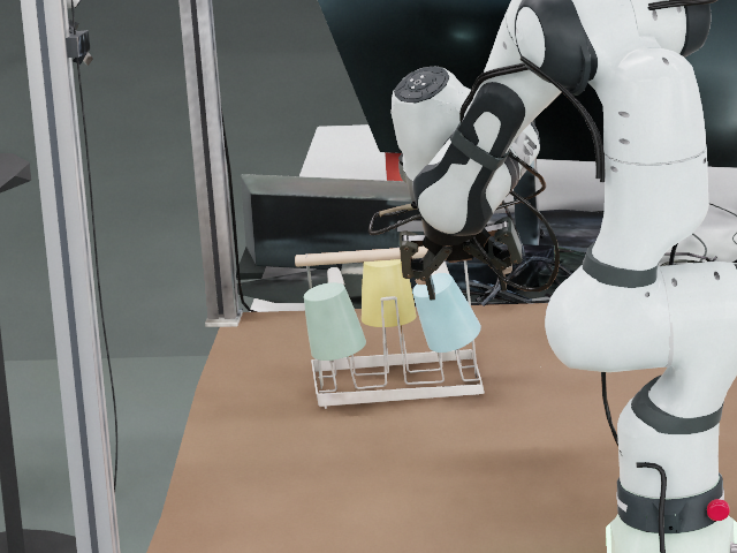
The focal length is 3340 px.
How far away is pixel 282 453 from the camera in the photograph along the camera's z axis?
4.30 meters

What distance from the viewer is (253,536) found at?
159.75 inches

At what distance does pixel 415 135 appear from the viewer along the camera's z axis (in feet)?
13.09

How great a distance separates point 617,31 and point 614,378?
97.4 cm

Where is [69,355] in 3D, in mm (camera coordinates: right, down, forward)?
(-317, 84, 3553)

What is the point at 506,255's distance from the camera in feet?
13.71

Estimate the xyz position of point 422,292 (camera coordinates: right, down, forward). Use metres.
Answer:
(0.070, 0.020, 4.373)

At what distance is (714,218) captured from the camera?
507.4 centimetres

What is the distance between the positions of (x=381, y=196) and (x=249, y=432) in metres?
0.65

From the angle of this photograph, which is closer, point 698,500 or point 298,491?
point 698,500

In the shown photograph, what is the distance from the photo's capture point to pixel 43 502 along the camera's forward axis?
6.03 meters

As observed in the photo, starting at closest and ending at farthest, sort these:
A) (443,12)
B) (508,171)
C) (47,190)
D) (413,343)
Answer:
(47,190) → (508,171) → (413,343) → (443,12)

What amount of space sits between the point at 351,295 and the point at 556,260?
80.0 cm

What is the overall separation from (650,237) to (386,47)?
1.59 m

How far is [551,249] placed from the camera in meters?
4.85

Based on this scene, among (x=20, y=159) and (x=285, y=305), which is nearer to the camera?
(x=285, y=305)

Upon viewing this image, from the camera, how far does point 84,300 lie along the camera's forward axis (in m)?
3.53
